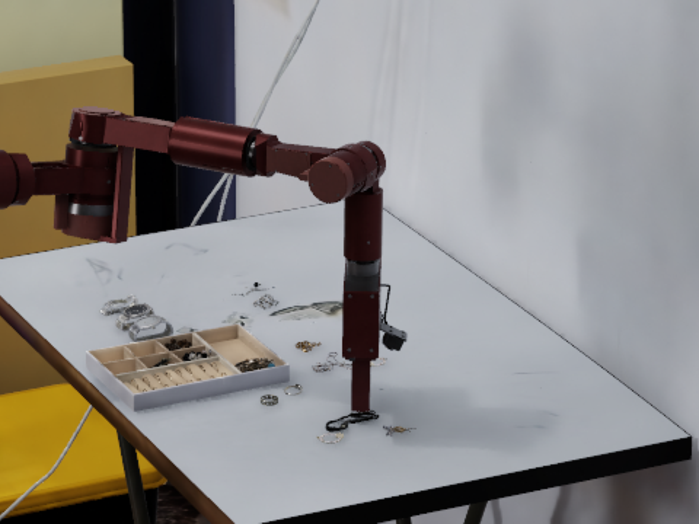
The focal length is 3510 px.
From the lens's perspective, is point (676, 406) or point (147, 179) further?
point (147, 179)

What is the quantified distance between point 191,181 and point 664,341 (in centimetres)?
137.8

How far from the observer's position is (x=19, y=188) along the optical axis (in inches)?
167.45

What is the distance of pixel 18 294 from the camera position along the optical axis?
15.350 feet

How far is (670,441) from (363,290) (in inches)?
16.49

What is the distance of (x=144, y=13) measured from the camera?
560.9cm

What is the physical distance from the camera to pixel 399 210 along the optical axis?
4961 millimetres

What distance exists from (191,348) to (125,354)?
84mm

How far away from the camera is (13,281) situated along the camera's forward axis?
472.3 centimetres

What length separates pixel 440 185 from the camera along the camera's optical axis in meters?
4.83

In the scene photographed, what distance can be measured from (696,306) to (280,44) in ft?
4.03

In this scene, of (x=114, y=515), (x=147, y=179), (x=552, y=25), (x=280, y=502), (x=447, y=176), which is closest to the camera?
(x=280, y=502)

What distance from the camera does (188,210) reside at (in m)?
5.53

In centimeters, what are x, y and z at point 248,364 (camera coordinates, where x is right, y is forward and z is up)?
(-12.8, 443.2, -13.0)

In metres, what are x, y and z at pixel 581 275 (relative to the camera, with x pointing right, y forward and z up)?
(0.297, 4.485, -0.018)

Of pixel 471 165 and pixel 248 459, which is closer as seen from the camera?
pixel 248 459

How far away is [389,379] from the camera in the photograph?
173.91 inches
